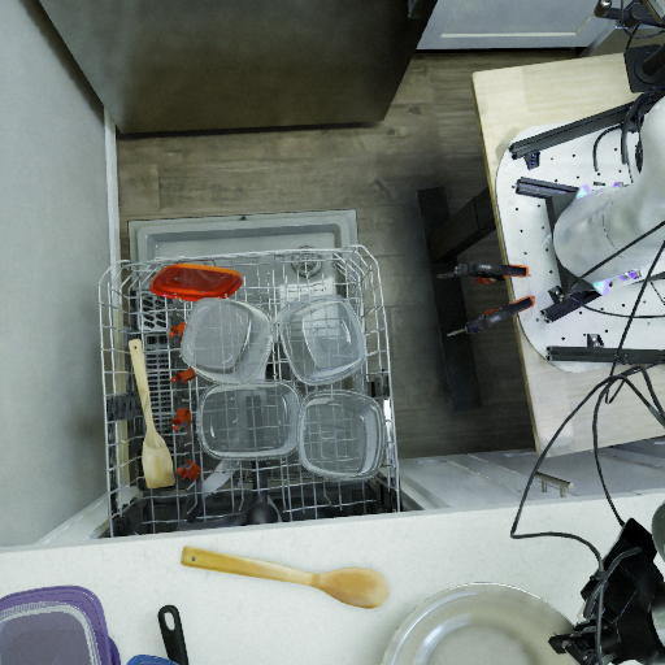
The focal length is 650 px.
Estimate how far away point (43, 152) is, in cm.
126.8
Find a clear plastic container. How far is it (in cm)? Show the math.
Position in the image: (217, 331)
Endpoints: (184, 330), (270, 351)
Span in pixels = √((270 - 184)² + (351 - 330)²) = 89 px
Actual span ≈ 17.0 cm
Distance from the camera = focal length · actual span / span in pixels = 650 · 17.0 / 89 = 124.2 cm
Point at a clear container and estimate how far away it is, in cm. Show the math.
Position in the image: (326, 329)
Endpoints: (308, 297), (336, 381)
Span in pixels = √((336 - 308)² + (381 - 297)²) = 89 px
Actual span ≈ 18.2 cm
Distance from the camera = focal length · actual span / span in pixels = 650 · 18.2 / 89 = 132.9 cm
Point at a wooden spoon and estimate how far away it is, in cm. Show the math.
Position in the image: (376, 586)
Endpoints: (182, 551), (389, 592)
Span in pixels = √((389 - 182)² + (592 - 551)²) = 211 px
Actual span ≈ 30.6 cm
Distance from the camera = focal length · actual span / span in pixels = 650 · 30.6 / 211 = 94.3 cm
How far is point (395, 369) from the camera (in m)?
1.914
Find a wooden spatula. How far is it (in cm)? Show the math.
Position in the image: (157, 478)
Endpoints: (136, 339), (161, 487)
Span in pixels = √((161 - 136)² + (487 - 339)²) = 150 px
Actual span ≈ 30.0 cm
Distance from the camera = focal length · actual span / span in pixels = 650 · 30.0 / 150 = 130.0 cm
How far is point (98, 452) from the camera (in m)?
1.535
